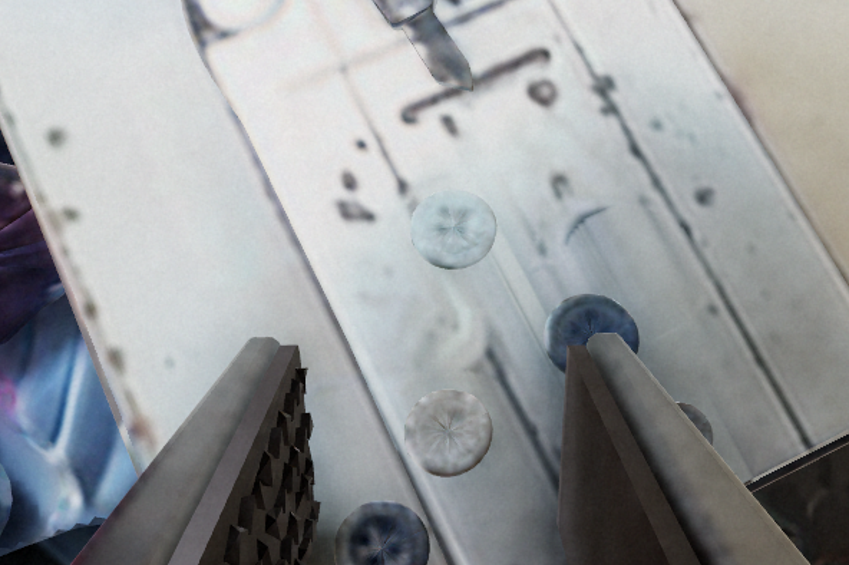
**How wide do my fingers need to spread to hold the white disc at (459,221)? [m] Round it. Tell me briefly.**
That'd be about 0.01 m.

